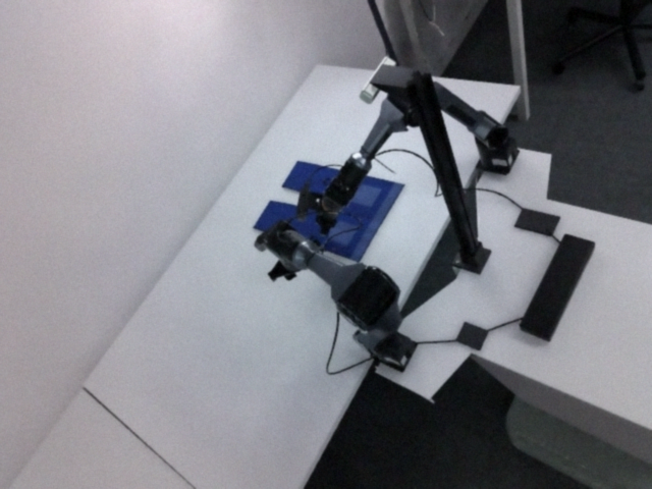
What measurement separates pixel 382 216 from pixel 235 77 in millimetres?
702

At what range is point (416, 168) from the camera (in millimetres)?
1457

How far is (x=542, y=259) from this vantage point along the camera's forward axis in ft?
3.882

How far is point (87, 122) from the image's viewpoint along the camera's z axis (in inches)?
51.40

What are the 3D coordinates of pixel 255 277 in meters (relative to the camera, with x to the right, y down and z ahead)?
(-0.211, 0.099, 1.473)

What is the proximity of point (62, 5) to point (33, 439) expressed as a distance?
1.192m

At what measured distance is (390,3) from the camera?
7.185 ft

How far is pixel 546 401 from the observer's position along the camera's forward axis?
1.447m

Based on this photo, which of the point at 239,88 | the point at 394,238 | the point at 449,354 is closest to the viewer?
the point at 449,354

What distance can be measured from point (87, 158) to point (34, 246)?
26.7 centimetres

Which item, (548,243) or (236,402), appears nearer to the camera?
(548,243)

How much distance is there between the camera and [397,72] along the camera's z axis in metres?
0.810

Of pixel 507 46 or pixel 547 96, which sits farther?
pixel 507 46

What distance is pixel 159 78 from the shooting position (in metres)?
1.431

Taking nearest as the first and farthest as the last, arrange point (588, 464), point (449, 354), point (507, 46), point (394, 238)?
point (449, 354)
point (394, 238)
point (588, 464)
point (507, 46)

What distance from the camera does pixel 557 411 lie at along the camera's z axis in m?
1.466

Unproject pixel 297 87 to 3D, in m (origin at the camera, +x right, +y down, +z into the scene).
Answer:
(-0.107, -0.600, 1.885)

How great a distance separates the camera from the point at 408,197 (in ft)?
4.638

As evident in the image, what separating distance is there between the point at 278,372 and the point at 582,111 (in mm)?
1857

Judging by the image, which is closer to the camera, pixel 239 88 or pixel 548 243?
pixel 548 243

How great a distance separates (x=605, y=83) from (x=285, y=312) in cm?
190.8

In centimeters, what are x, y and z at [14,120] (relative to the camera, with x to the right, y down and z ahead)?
(-73.7, -29.3, 117.2)

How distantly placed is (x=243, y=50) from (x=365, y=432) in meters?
1.431
